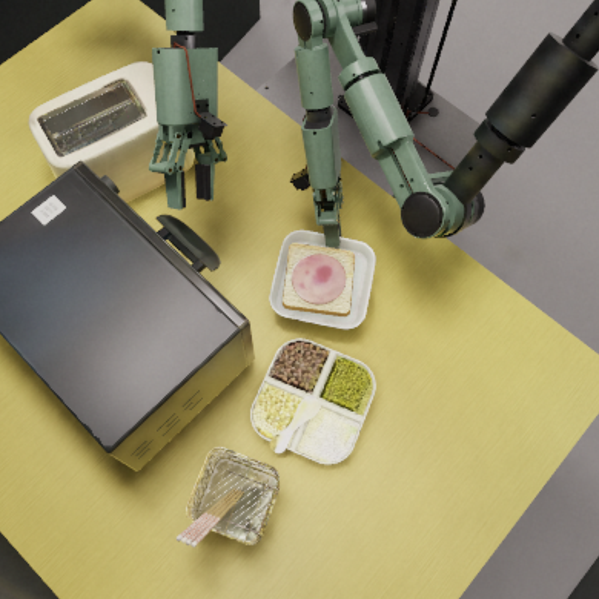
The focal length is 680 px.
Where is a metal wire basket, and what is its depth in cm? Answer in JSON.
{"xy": [254, 499], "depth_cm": 97.8}
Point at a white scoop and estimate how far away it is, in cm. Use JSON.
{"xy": [306, 410], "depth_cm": 101.7}
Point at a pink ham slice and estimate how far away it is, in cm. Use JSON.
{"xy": [327, 283], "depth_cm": 106.2}
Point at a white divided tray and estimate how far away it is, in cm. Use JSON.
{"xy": [332, 357], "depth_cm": 105.3}
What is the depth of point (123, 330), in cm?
87.8
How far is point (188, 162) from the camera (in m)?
1.167
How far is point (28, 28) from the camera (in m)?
1.492
